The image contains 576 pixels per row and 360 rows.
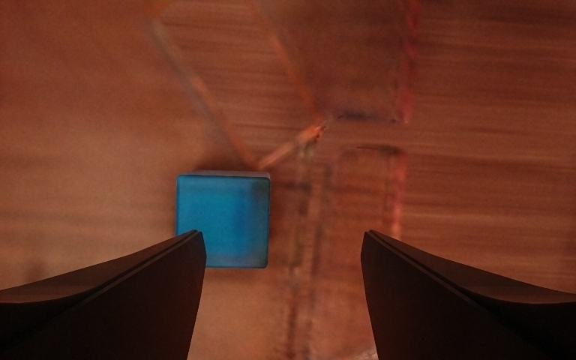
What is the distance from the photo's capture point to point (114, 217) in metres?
0.184

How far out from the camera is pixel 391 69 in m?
0.184

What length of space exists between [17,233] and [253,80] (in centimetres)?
11.0

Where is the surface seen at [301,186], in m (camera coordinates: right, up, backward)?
(0.006, -0.003, -0.186)

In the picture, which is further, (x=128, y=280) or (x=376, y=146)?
(x=376, y=146)

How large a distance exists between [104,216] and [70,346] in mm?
137

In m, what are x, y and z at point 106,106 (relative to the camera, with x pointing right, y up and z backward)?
(-0.070, 0.028, -0.180)

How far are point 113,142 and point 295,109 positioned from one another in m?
0.072

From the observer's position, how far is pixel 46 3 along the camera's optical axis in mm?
176

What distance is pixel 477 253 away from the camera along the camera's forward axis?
192 mm

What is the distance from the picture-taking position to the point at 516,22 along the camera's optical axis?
0.185 meters

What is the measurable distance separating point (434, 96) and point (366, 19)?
0.041m

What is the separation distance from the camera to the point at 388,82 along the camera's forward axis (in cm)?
18.5

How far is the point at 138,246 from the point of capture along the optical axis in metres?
0.185

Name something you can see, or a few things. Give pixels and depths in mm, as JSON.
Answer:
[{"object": "blue cube block", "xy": [226, 202], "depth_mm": 154}]

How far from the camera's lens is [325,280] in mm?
190

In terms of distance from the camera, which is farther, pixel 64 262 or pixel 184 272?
pixel 64 262
